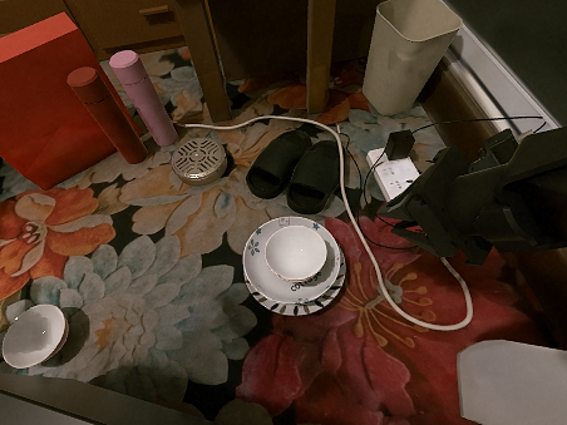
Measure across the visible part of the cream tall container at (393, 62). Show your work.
Real span ~ 16.9 cm
Edge pixels: (372, 33), (432, 71)
Span in pixels = sqrt((432 - 372)**2 + (71 - 33)**2) = 71 px
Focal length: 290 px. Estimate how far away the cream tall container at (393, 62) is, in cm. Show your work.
Distance = focal length * real span / span in pixels = 290 * 16.9 / 71 = 69.0 cm
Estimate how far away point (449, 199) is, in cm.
25.8
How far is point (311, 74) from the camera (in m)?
0.704
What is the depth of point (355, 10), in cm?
79.7
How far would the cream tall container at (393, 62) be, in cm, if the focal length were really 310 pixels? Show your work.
Distance = focal length * real span / span in pixels = 310 * 16.9 / 71 = 73.8 cm
